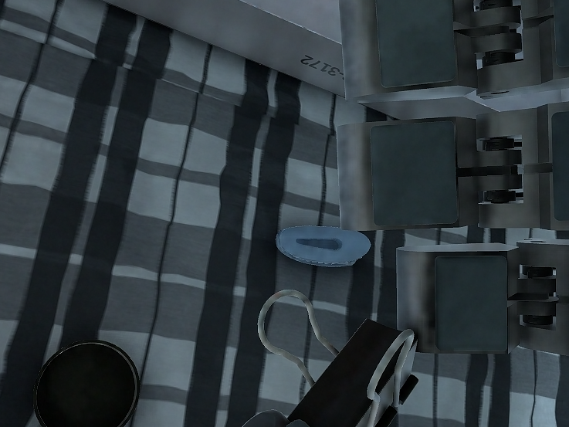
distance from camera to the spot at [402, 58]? around 11.3 centimeters
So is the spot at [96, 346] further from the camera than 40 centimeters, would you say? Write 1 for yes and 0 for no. 0
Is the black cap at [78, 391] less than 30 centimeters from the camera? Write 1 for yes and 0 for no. 1
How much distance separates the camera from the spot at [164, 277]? around 20.1 centimeters
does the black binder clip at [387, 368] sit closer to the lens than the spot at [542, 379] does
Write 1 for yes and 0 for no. 1
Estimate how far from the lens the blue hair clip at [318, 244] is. around 22.1 centimeters
